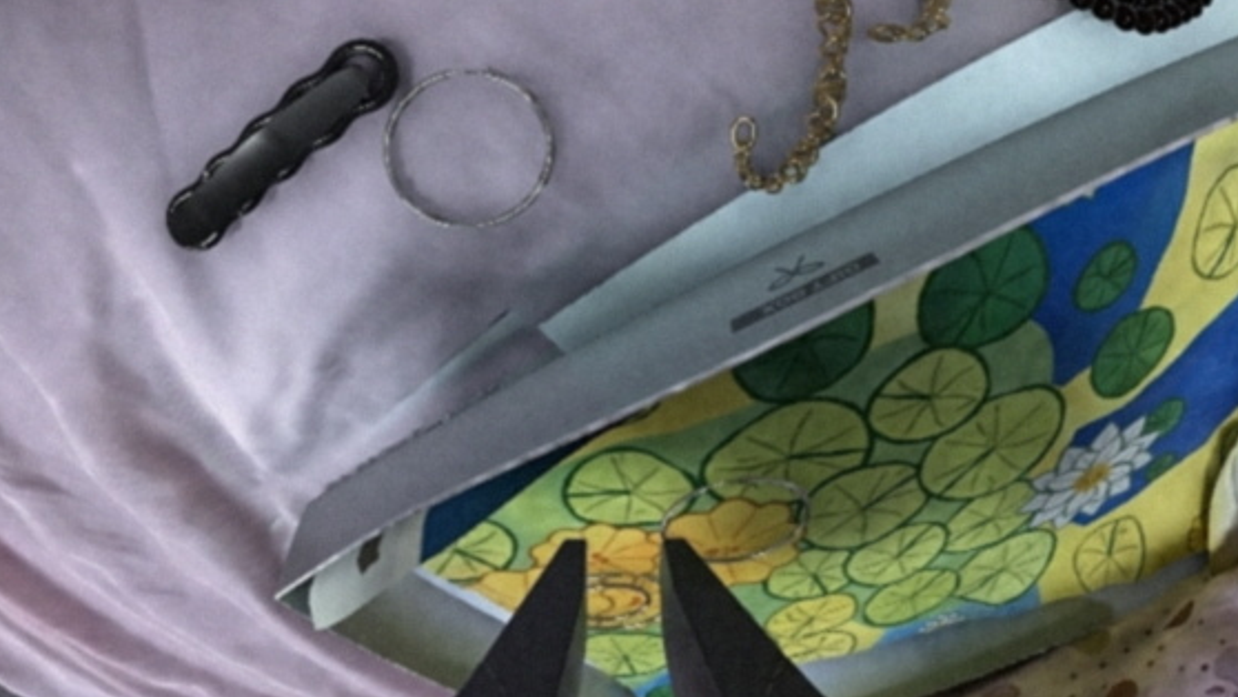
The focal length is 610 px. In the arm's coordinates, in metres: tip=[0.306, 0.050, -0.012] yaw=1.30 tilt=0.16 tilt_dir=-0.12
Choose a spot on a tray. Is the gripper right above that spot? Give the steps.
Tray: at (1012, 456)
Where the gripper would land: (612, 375)
Error right in the image ≈ 0.139 m
Error up in the image ≈ -0.040 m
Image right, in the arm's axes = (cos(yaw), sin(yaw)) = (cos(1.30), sin(1.30)) = (0.267, 0.964)
Image up, in the arm's axes = (-sin(yaw), cos(yaw)) = (-0.964, 0.267)
Move = error right × image right + error up × image up = 0.139 × (0.267, 0.964) + (-0.040) × (-0.964, 0.267) = (0.076, 0.123) m
Goal = tip + move = (0.306, 0.050) + (0.076, 0.123) = (0.382, 0.173) m
Length of the move = √(0.076² + 0.123²) = 0.145 m
Lined up (within 0.02 m)? 0.145 ≥ 0.02, so no
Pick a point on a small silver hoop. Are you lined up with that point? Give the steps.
Small silver hoop: at (549, 125)
Where the gripper would land: (612, 375)
Error right in the image ≈ -0.013 m
Error up in the image ≈ 0.058 m
Image right, in the arm's axes = (cos(yaw), sin(yaw)) = (cos(1.30), sin(1.30)) = (0.267, 0.964)
Image up, in the arm's axes = (-sin(yaw), cos(yaw)) = (-0.964, 0.267)
Move = error right × image right + error up × image up = -0.013 × (0.267, 0.964) + 0.058 × (-0.964, 0.267) = (-0.059, 0.003) m
Goal = tip + move = (0.306, 0.050) + (-0.059, 0.003) = (0.247, 0.053) m
Length of the move = √((-0.059)² + 0.003²) = 0.059 m
Lined up (within 0.02 m)? 0.059 ≥ 0.02, so no
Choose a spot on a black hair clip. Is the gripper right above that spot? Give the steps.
Black hair clip: at (220, 192)
Where the gripper would land: (612, 375)
Error right in the image ≈ -0.076 m
Error up in the image ≈ 0.055 m
Image right, in the arm's axes = (cos(yaw), sin(yaw)) = (cos(1.30), sin(1.30)) = (0.267, 0.964)
Image up, in the arm's axes = (-sin(yaw), cos(yaw)) = (-0.964, 0.267)
Move = error right × image right + error up × image up = -0.076 × (0.267, 0.964) + 0.055 × (-0.964, 0.267) = (-0.073, -0.059) m
Goal = tip + move = (0.306, 0.050) + (-0.073, -0.059) = (0.233, -0.009) m
Length of the move = √((-0.073)² + (-0.059)²) = 0.094 m
Lined up (within 0.02 m)? 0.094 ≥ 0.02, so no
